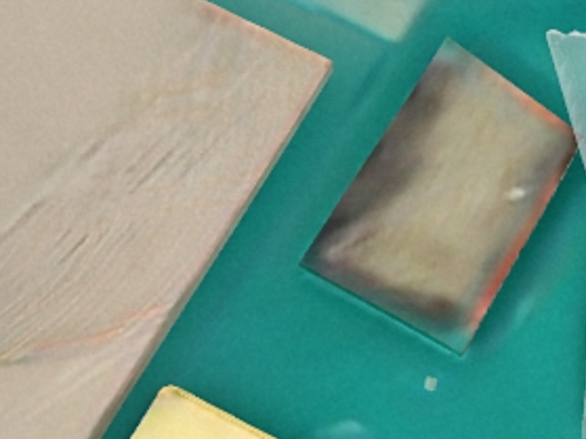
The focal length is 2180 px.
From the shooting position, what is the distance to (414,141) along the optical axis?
49.0cm

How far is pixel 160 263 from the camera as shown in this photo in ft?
1.564

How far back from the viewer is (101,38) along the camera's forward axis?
49.9cm

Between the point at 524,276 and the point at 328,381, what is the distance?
5.0 cm

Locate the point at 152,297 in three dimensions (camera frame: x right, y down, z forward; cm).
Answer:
(-3.1, 1.7, 47.4)

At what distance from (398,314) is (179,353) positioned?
1.91 inches

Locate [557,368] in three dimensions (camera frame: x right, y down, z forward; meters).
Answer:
(0.057, 0.032, 0.473)

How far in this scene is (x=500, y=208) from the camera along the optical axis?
19.00 inches

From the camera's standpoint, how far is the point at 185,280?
1.558 ft

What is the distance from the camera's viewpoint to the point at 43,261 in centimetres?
47.8

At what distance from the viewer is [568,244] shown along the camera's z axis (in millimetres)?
485

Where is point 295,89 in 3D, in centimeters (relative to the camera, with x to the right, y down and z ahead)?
(0.0, -2.9, 49.2)

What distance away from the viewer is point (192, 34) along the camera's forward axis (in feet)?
1.636

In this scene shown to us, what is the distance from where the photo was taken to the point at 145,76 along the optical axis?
0.495 meters

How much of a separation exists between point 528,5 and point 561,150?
4.2 centimetres
